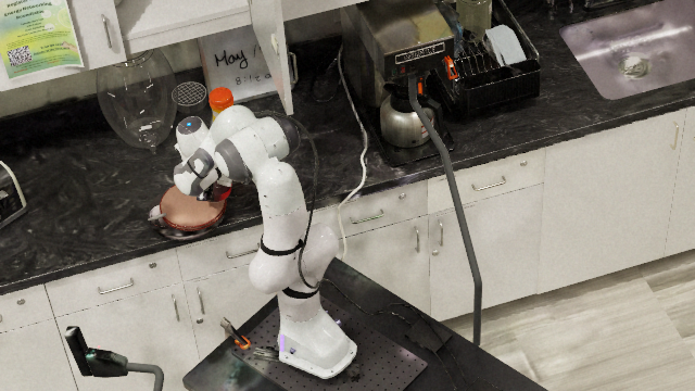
What's the depth to the clear glass container at (150,91)? [centimeters] Return JSON.

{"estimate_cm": 427}

Along the viewing direction, how far away is the black holder at (489,92)? [centimeters] Return JSON.

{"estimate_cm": 438}

Determine whether point (338,85) or point (348,370) is closer to the camera. Return JSON.

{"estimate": "point (348,370)"}

From the camera, how far is the drawer at (97,285)? [centimeters] Return JSON.

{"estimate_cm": 424}

Camera-to-point (50,126) range? [centimeters] Return JSON.

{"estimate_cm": 453}

Estimate the real-world distance between the clear glass container at (150,91) and the drawer at (97,285). [centimeters] Return JSON.

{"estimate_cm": 60}

